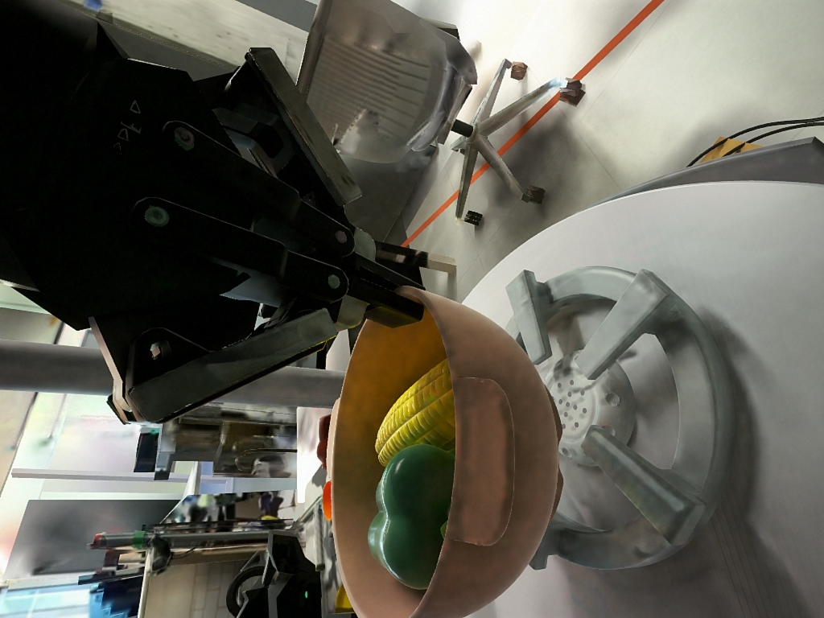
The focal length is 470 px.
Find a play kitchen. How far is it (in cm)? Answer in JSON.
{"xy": [708, 455], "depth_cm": 15.7}
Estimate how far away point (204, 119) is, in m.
0.145
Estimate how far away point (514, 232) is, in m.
1.751
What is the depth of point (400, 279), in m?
0.183
